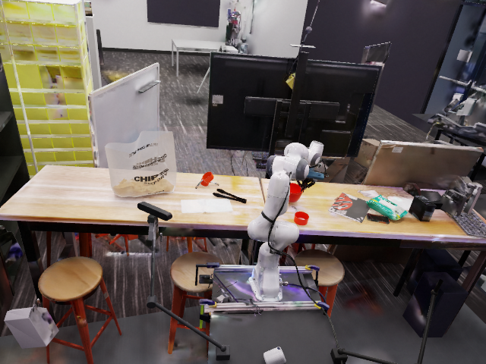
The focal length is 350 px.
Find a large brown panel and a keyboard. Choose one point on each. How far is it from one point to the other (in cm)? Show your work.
Large brown panel: pixel (389, 160), depth: about 251.7 cm
Keyboard: pixel (476, 229), depth: about 224.3 cm
Offset in the image plane: about 63.7 cm
Depth offset = 251.7 - 224.3 = 27.4 cm
Total distance = sqrt(offset in the image plane^2 + depth offset^2) = sqrt(63.7^2 + 27.4^2) = 69.3 cm
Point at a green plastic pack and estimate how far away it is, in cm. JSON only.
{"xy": [386, 207], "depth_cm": 230.0}
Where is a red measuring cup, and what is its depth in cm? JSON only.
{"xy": [302, 220], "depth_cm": 208.8}
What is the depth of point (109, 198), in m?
2.143
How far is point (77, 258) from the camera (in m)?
2.090
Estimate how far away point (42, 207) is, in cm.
199.3
